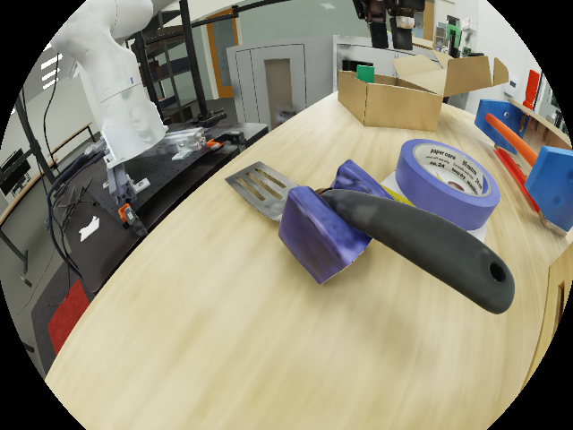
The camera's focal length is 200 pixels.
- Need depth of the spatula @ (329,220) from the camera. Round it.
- Approximately 9 centimeters.
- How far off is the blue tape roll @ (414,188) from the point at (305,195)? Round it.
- Approximately 10 centimeters.
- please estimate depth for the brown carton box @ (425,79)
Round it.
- Approximately 29 centimeters.
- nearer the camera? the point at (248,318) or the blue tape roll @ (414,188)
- The point at (248,318).
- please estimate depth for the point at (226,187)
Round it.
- Approximately 19 centimeters.
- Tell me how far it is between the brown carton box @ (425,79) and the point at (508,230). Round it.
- Approximately 36 centimeters.
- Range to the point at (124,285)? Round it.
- Approximately 12 centimeters.
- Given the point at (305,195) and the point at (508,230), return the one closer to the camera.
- The point at (305,195).
